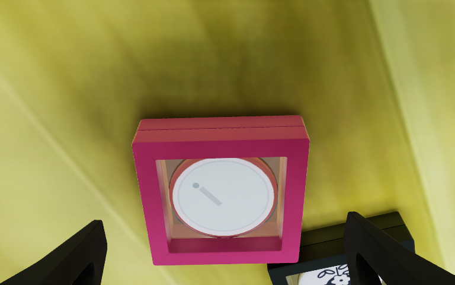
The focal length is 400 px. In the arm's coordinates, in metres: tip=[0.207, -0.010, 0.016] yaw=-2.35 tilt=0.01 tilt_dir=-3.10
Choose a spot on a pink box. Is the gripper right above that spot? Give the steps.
Pink box: pixel (192, 226)
Spot straight below the gripper: (225, 184)
Offset right in the picture ≈ -0.015 m
Offset up in the picture ≈ -0.023 m
Picture right, in the arm's axes = (cos(yaw), sin(yaw)) = (cos(-2.35), sin(-2.35)) = (-0.703, -0.711)
Picture up, in the arm's axes = (-sin(yaw), cos(yaw)) = (0.711, -0.703)
Move = offset right × picture right + offset up × picture up = -0.015 × (-0.703, -0.711) + (-0.023) × (0.711, -0.703) = (-0.006, 0.027) m
Target = tip + move = (0.207, -0.010) + (-0.006, 0.027) = (0.201, 0.017) m
Distance to move = √((-0.006)² + 0.027²) = 0.028 m
Lined up (within 0.02 m)? 0.028 ≥ 0.02, so no
